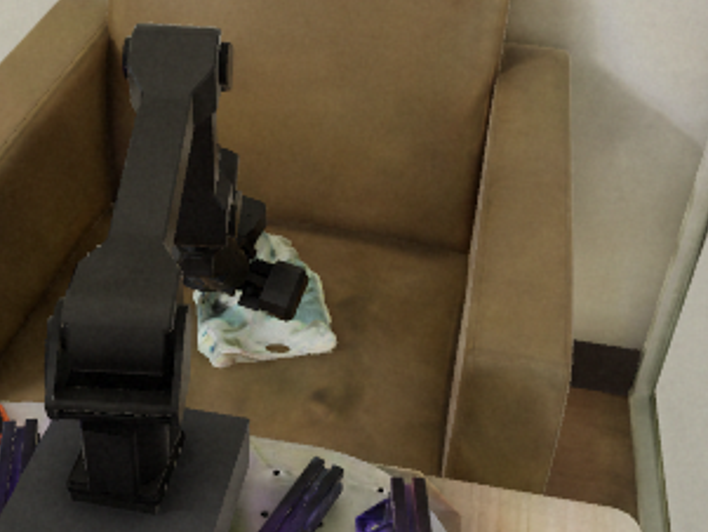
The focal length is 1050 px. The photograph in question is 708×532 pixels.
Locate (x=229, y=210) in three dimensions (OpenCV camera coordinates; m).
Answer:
(-0.125, -0.055, 1.050)

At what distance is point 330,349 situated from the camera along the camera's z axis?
1309 millimetres

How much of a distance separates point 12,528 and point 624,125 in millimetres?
1239

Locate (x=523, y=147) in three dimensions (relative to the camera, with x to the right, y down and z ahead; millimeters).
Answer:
(209, -147, 1302)

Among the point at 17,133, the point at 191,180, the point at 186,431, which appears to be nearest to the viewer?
the point at 186,431

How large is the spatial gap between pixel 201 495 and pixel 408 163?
2.811 feet

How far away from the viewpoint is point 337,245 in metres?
1.523

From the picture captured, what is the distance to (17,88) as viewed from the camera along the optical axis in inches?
52.34

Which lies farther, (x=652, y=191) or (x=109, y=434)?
(x=652, y=191)

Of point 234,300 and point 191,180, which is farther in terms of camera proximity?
point 234,300

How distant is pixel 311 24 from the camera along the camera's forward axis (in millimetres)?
1433

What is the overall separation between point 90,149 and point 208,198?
56.1cm

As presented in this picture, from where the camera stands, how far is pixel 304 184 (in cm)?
154.4

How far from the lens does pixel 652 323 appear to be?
1888 millimetres

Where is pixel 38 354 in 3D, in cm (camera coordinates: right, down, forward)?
(-38.5, 10.8, 128.5)

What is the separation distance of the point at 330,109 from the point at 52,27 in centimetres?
41.2

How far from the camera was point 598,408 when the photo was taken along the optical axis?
195.9 centimetres

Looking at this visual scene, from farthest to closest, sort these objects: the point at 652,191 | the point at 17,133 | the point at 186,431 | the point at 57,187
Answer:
1. the point at 652,191
2. the point at 57,187
3. the point at 17,133
4. the point at 186,431

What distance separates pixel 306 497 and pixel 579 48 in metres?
1.042

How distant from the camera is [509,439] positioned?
3.464ft

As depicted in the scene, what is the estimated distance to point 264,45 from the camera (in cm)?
144.8

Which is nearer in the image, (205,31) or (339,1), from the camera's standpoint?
(205,31)

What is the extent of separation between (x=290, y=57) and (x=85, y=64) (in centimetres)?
28.1
